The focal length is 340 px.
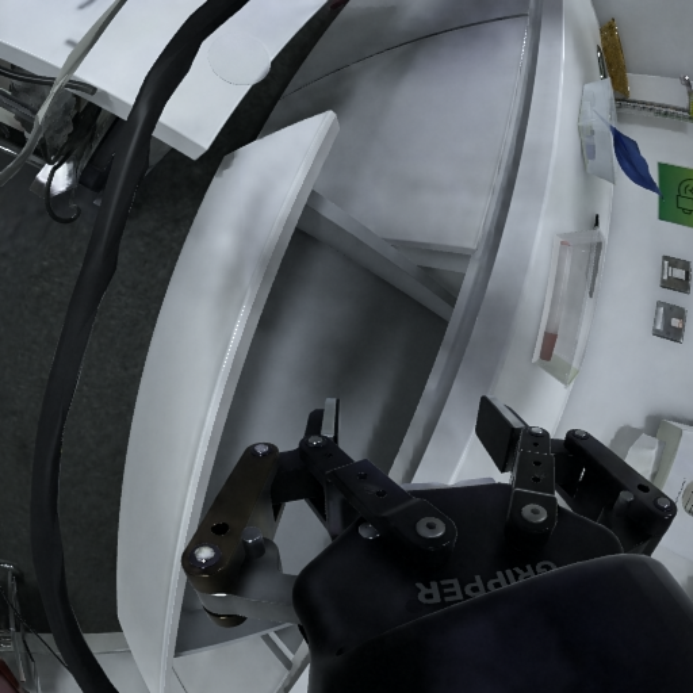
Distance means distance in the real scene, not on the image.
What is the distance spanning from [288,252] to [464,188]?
199 mm

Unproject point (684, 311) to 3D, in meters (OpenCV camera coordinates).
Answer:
(0.773, -0.079, 0.494)

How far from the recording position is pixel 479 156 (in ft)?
1.033

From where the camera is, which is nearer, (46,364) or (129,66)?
(129,66)

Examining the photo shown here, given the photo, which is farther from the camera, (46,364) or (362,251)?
(46,364)

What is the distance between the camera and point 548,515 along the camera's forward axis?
6.1cm

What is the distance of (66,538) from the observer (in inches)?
29.76

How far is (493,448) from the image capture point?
0.135 metres

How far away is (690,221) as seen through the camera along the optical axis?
1.597ft

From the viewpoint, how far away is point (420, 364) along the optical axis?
20.85 inches

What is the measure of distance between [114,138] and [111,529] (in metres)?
1.230

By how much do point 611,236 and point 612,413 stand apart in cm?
44.6

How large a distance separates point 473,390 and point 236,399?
0.224 meters

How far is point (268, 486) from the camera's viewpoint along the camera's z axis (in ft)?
0.307

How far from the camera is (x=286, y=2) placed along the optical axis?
17.5cm

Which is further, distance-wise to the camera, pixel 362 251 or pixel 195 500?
pixel 362 251

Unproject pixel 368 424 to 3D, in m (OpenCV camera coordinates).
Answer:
(0.032, 0.113, 0.481)
